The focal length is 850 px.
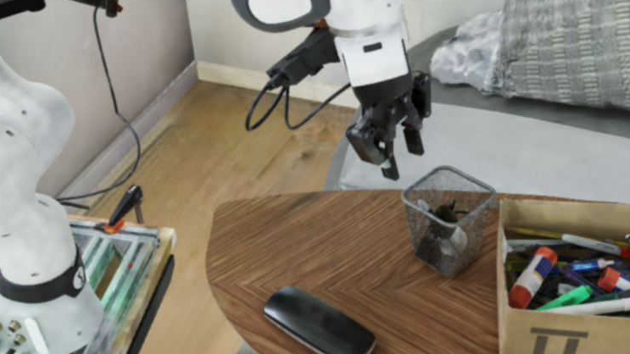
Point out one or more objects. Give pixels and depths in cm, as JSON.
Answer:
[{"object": "black glasses case", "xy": [342, 350], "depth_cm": 106.4}]

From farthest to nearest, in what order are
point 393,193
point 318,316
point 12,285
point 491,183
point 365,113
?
point 491,183
point 393,193
point 12,285
point 318,316
point 365,113

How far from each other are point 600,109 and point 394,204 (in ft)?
3.570

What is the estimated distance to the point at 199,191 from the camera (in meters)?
2.889

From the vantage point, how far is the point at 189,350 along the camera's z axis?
2.343 m

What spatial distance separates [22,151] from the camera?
1.094 metres

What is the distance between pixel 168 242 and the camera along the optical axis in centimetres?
156.9

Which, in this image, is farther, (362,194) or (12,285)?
(362,194)

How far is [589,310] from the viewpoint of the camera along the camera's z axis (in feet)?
3.428

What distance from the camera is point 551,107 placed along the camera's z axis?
220.2cm

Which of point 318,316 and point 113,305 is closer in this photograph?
point 318,316

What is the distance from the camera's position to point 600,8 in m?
2.064

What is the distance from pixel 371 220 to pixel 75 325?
473 mm

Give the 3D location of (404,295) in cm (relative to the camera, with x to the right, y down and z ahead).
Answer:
(12.1, 16.1, 116.0)

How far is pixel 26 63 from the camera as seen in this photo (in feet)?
8.168

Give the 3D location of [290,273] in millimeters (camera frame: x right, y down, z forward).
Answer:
(-35, 136, 1208)

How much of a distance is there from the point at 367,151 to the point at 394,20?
0.163 meters

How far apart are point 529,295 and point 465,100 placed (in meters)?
1.321
